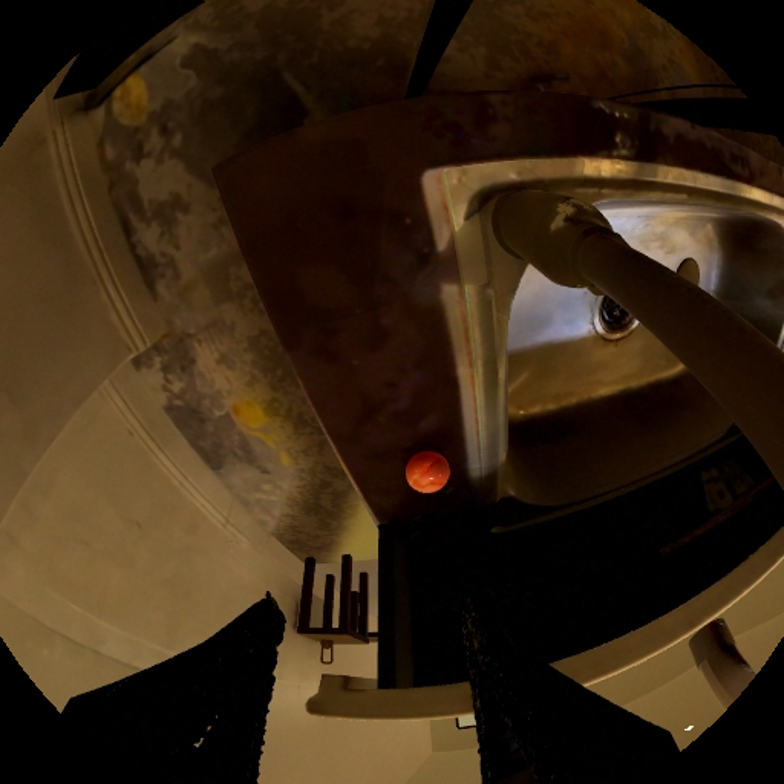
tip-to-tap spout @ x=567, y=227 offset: right: 81 mm / up: 134 mm / forward: 54 mm
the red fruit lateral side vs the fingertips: right
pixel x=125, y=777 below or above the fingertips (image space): below
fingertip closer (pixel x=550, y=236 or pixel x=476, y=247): pixel x=550, y=236
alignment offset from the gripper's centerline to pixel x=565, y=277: right: 86 mm / up: 113 mm
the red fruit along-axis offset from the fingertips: 177 mm
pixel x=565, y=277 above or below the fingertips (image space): above
